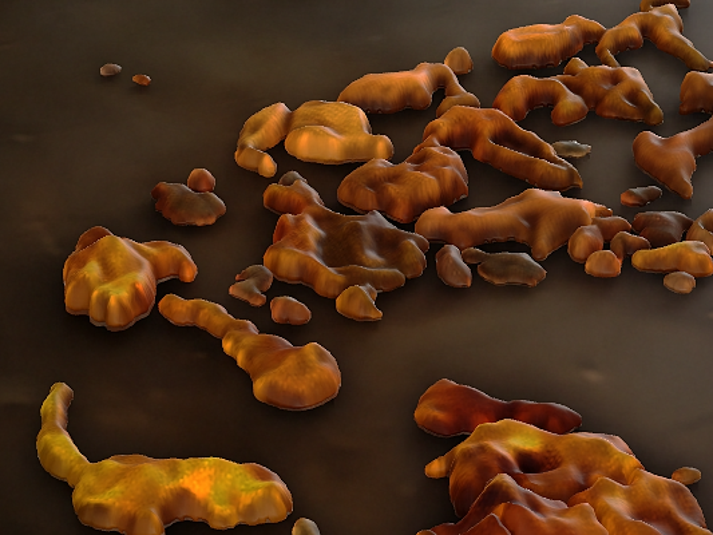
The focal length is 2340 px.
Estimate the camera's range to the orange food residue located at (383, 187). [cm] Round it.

50

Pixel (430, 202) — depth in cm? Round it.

50

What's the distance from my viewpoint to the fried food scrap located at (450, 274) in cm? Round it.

48

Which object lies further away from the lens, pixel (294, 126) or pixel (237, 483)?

pixel (294, 126)

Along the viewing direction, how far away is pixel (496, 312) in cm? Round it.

48

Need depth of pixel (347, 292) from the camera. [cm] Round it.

47

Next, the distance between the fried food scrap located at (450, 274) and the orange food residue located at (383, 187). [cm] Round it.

3

